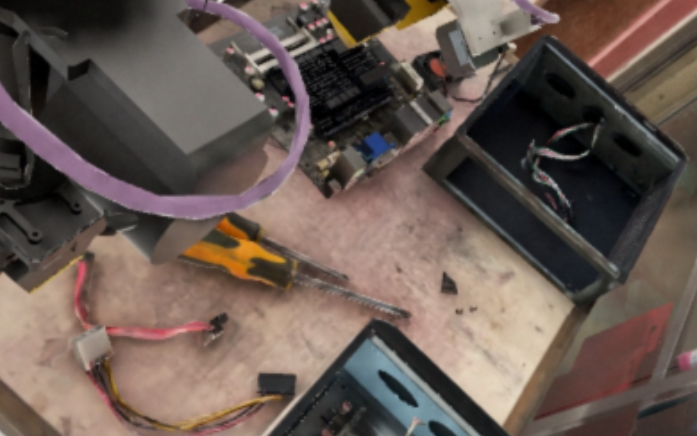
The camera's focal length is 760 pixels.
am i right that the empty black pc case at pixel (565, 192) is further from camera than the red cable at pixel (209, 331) yes
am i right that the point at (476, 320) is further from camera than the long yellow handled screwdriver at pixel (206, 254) yes
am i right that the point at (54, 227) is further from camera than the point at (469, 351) no
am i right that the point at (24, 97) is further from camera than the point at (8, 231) no
